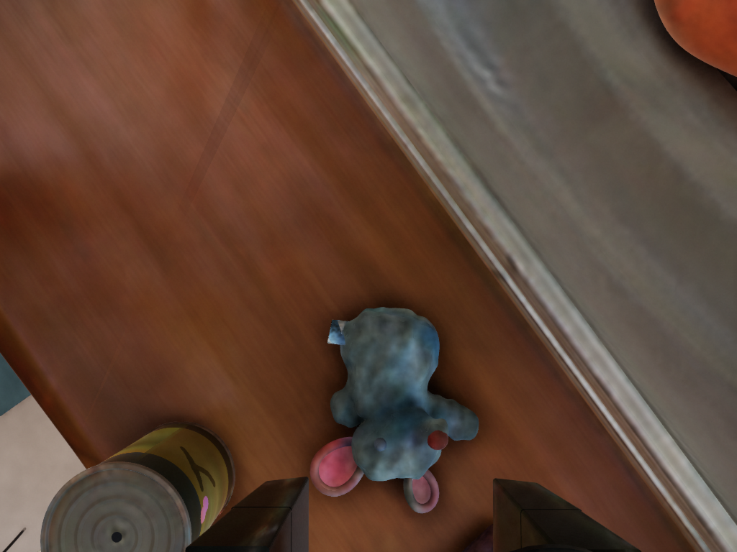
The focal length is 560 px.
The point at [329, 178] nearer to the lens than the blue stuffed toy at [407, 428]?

No.

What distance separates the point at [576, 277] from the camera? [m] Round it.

About 0.17 meters.

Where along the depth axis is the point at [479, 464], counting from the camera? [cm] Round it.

About 22 centimeters.

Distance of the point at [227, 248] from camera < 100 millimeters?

No.

